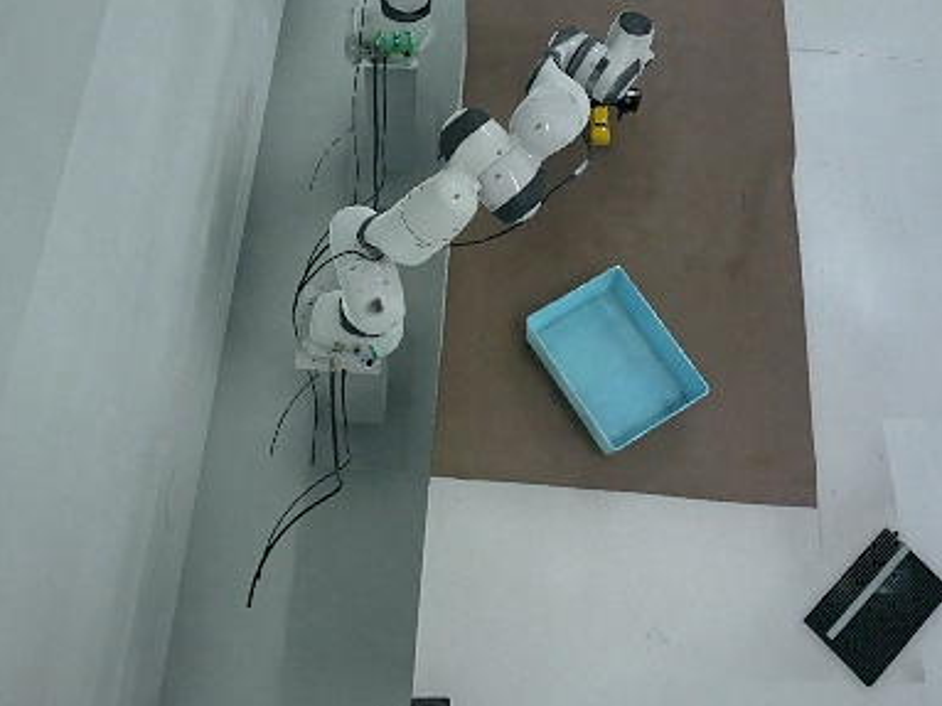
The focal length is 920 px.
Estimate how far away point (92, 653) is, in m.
1.825
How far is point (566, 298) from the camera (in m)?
1.903
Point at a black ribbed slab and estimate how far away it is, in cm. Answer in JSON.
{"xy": [901, 603], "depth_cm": 177.6}
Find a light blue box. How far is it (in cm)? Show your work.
Position in the image: (593, 350)
Endpoints: (570, 293), (659, 424)
Size in the image = sqrt((659 - 570)^2 + (424 - 293)^2) = 158 px
Actual size ≈ 32.7 cm
Depth = focal length * actual size / size in the image = 920 * 32.7 / 158 = 190.4 cm
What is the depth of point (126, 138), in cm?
176.0
